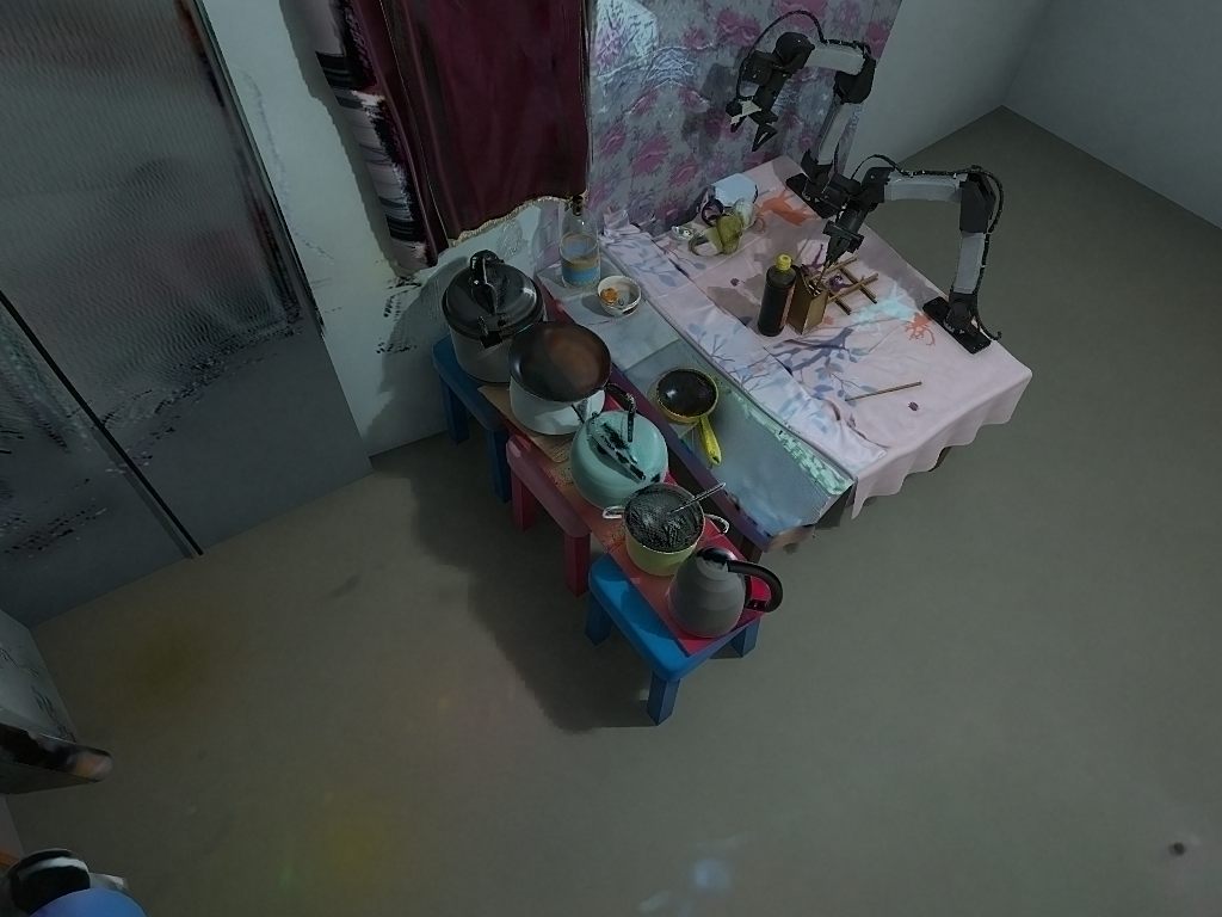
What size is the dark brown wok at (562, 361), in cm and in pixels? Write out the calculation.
Physical span ~ 25.4 cm
Edge pixels: (505, 361), (612, 361)
Span in the image = 612 - 505 = 107 px
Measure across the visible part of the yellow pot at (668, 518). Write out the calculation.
Physical span ~ 26.0 cm
Edge pixels: (627, 549), (725, 484)
Span in the image = sqrt((725 - 627)**2 + (549 - 484)**2) = 118 px
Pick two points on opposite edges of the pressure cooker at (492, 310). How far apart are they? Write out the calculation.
Physical span ~ 29.6 cm
Edge pixels: (460, 367), (517, 268)
Span in the image = sqrt((517 - 460)**2 + (367 - 268)**2) = 114 px
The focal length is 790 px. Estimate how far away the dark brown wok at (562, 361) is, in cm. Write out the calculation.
Distance from the camera = focal length * physical span / span in the image = 790 * 25.4 / 107 = 187.5 cm
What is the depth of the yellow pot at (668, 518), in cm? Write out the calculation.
Distance from the camera = focal length * physical span / span in the image = 790 * 26.0 / 118 = 174.1 cm
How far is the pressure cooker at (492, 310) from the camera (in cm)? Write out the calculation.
Distance from the camera = focal length * physical span / span in the image = 790 * 29.6 / 114 = 205.1 cm
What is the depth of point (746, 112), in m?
2.06
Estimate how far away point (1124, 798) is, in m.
2.00
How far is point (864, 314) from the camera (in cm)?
221.3
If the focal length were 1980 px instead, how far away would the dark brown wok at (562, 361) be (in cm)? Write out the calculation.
Distance from the camera = focal length * physical span / span in the image = 1980 * 25.4 / 107 = 470.0 cm
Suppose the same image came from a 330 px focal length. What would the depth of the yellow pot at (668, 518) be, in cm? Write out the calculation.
Distance from the camera = focal length * physical span / span in the image = 330 * 26.0 / 118 = 72.7 cm
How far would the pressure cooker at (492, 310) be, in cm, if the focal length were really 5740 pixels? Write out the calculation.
Distance from the camera = focal length * physical span / span in the image = 5740 * 29.6 / 114 = 1490.4 cm
